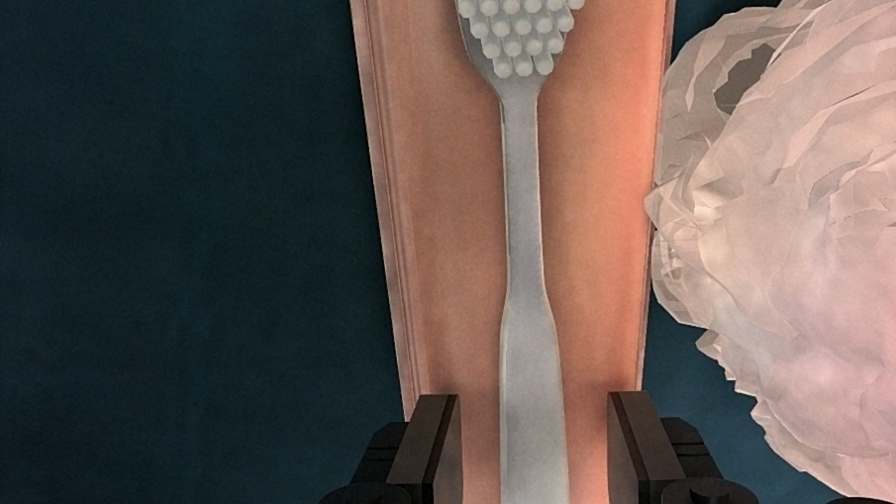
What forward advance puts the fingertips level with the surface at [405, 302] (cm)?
Something like 2.0 centimeters.
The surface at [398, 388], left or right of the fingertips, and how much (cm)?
Should be 2.9 centimeters to the left.
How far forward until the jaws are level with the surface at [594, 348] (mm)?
Looks like 9 millimeters.
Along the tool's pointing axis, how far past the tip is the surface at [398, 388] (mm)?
About 36 millimeters.
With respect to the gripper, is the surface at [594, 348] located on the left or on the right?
Pretty sure it's right.
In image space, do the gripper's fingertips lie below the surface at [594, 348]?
Yes.
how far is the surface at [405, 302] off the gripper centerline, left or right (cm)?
That's 2.5 centimeters to the left.
